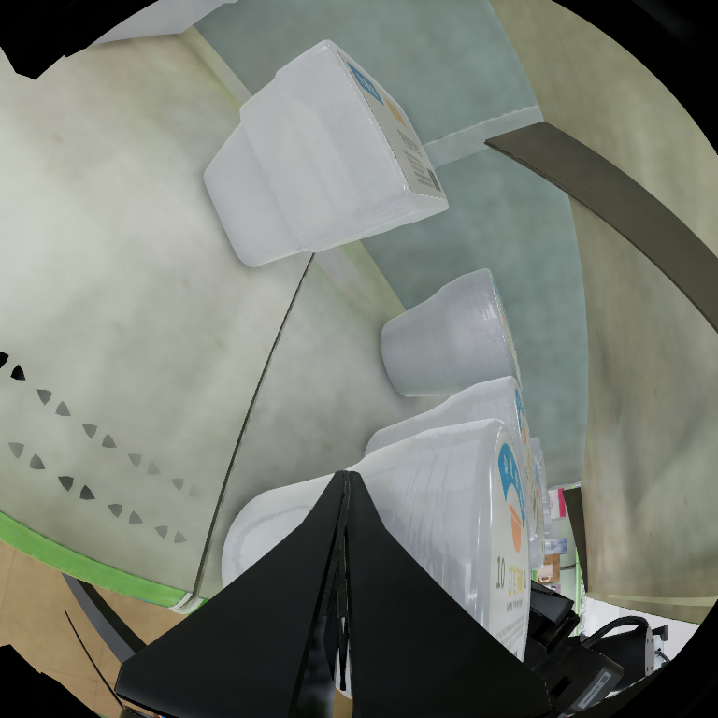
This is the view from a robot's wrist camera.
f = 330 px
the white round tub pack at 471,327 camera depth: 295mm
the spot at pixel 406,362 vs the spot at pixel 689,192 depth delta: 267mm
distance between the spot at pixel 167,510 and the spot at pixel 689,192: 282mm
